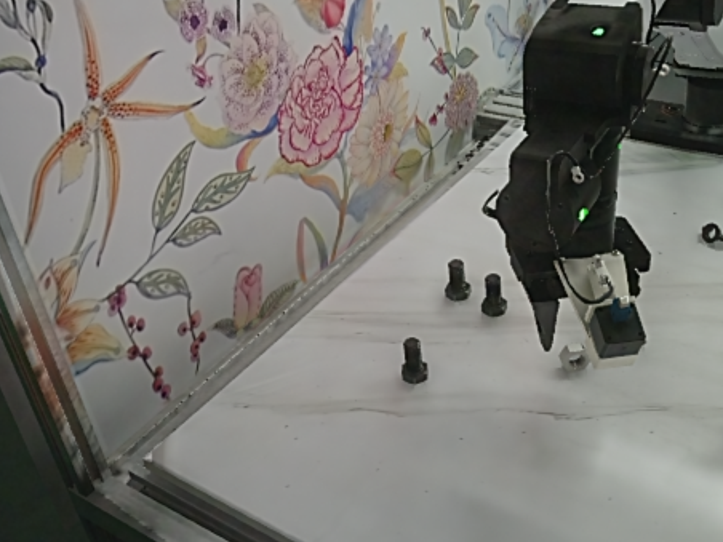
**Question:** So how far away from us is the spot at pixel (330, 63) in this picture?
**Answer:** 40.5 inches

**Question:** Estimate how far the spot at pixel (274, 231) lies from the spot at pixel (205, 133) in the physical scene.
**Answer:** 6.3 inches

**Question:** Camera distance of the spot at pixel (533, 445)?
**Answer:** 31.0 inches

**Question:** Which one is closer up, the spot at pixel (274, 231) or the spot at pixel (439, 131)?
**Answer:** the spot at pixel (274, 231)

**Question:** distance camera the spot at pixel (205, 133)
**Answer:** 35.5 inches

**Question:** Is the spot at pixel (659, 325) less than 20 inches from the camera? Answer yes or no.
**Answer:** no

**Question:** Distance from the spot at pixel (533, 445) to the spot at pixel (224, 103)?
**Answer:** 16.9 inches

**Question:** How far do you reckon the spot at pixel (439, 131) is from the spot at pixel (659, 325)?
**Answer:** 18.4 inches

